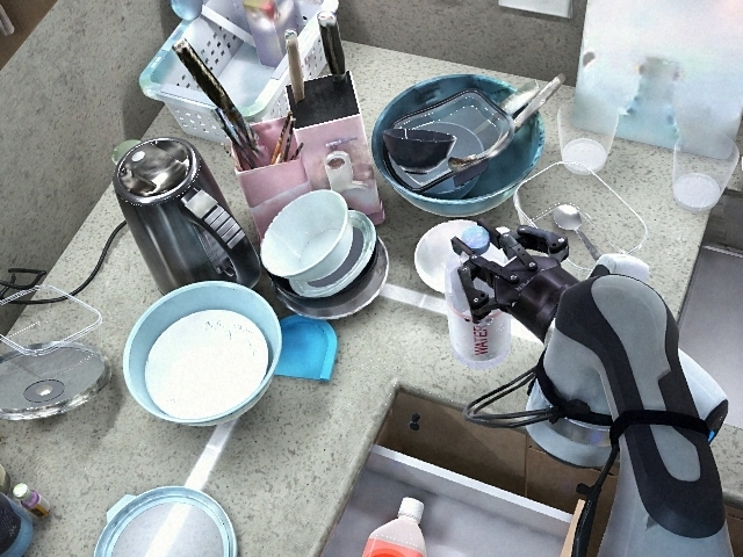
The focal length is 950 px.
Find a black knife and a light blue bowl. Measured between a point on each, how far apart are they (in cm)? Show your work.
Black knife: at (217, 96), depth ≈ 136.4 cm
Light blue bowl: at (154, 316), depth ≈ 134.0 cm
Gap in the image plane ≈ 32.6 cm
Depth gap = 136.4 - 134.0 = 2.4 cm
Total distance = sqrt(gap in the image plane^2 + depth gap^2) = sqrt(32.6^2 + 2.4^2) = 32.7 cm
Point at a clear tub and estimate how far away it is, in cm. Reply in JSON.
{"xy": [51, 318], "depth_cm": 146.0}
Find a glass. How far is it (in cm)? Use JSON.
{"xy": [576, 129], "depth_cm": 150.4}
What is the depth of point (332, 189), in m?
1.408
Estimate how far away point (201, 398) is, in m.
1.342
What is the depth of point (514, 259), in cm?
103.0
